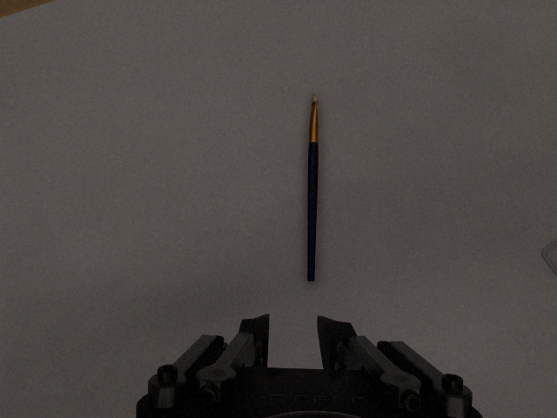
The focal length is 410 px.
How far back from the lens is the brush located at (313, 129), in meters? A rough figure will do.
approx. 0.33 meters
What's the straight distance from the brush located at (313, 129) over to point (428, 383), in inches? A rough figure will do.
approx. 9 inches
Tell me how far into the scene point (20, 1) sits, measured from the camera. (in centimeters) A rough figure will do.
approx. 39 centimeters
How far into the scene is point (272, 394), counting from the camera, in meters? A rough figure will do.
approx. 0.12 meters
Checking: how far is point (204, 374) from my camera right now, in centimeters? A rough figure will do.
approx. 12 centimeters
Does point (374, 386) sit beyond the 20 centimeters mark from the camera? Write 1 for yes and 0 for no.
0
